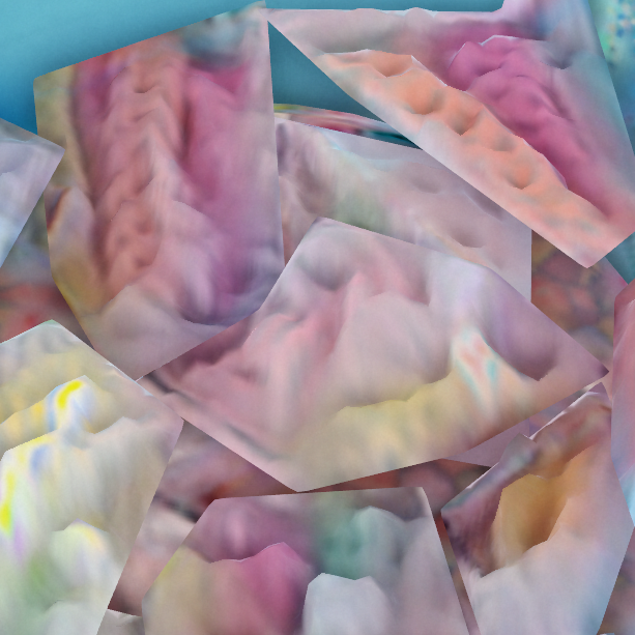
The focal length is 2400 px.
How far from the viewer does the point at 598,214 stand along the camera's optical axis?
1.508 ft

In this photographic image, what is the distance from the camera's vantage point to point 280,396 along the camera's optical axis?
44.6 cm

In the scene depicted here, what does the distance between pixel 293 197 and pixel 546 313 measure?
5.6 centimetres

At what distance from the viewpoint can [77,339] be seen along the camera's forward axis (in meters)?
0.446

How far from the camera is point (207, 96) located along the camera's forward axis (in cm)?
48.3

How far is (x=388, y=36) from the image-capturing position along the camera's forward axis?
1.592 ft

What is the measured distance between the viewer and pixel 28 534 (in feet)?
1.374

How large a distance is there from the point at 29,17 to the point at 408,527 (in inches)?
5.53

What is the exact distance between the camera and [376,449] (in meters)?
0.443

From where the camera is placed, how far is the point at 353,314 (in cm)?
44.8

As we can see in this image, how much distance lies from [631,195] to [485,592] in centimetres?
8.5

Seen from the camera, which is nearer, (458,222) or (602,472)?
(602,472)

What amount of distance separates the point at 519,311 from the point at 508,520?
0.137 feet

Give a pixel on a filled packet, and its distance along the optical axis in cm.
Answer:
(441, 354), 45.0 cm

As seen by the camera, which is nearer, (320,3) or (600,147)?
(600,147)

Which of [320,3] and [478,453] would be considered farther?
[320,3]

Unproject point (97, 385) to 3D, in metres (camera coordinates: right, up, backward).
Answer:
(-0.040, -0.012, -0.436)

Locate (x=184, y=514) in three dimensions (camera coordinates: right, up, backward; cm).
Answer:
(-2.5, -3.8, -45.8)
